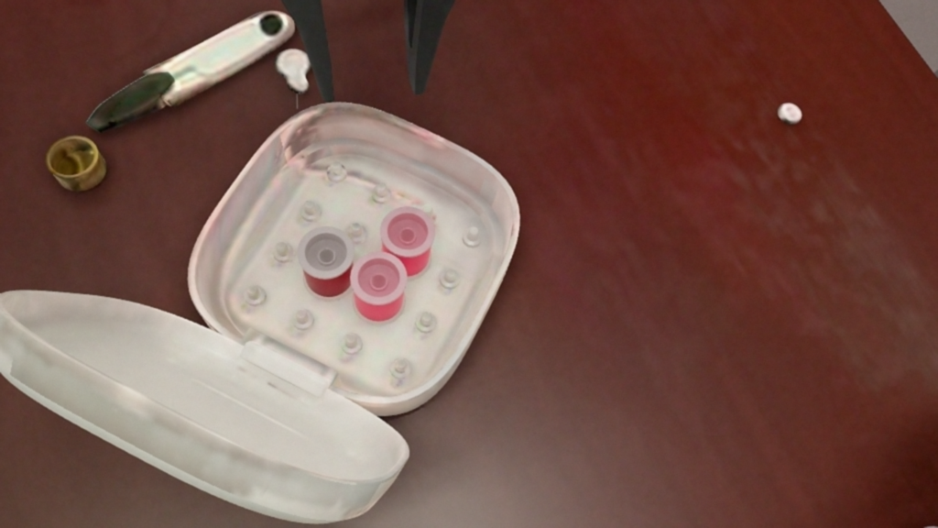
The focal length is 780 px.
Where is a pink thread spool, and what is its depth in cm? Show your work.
Pixel: (416, 240)
Opposite edges: (382, 243), (432, 243)
Apparent size = 432 - 382 = 50 px
Real size ~ 2.0 cm
Depth = focal length * real size / apparent size = 780 * 2.0 / 50 = 31.2 cm
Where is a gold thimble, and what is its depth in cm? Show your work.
Pixel: (71, 171)
Opposite edges: (57, 140), (96, 185)
Apparent size = sqrt((96 - 57)**2 + (185 - 140)**2) = 60 px
Real size ~ 2.4 cm
Depth = focal length * real size / apparent size = 780 * 2.4 / 60 = 31.2 cm
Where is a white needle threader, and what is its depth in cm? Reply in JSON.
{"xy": [293, 71], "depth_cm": 37.6}
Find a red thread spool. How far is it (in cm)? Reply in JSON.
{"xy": [330, 277], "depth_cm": 30.7}
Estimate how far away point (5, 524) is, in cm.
28.8
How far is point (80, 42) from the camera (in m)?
0.372
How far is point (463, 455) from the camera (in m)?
0.315
